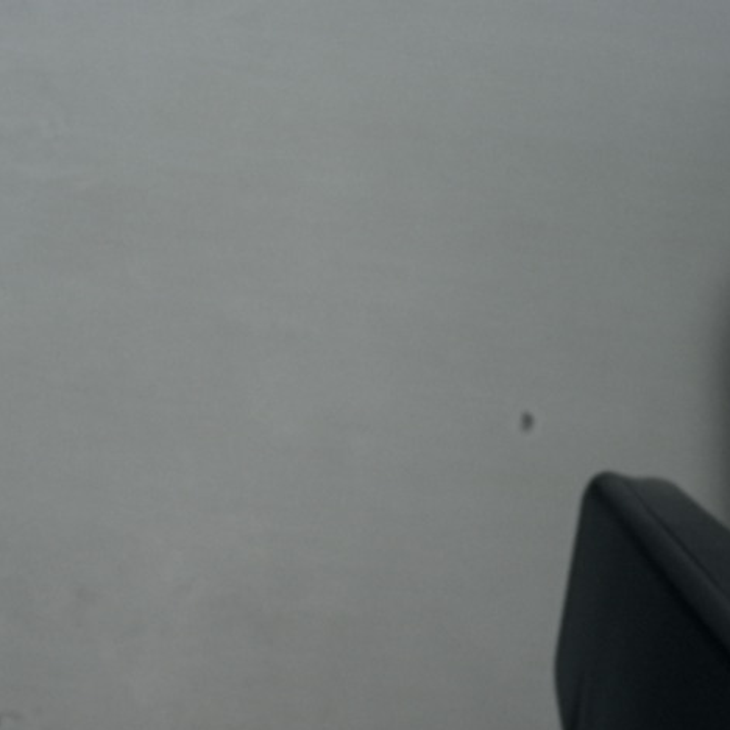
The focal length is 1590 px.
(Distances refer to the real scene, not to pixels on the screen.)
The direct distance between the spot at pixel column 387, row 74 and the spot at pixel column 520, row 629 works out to 0.129m.
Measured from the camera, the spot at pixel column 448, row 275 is 0.360m away.
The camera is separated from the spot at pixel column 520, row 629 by 0.347m.
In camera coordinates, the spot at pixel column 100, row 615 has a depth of 0.338m.
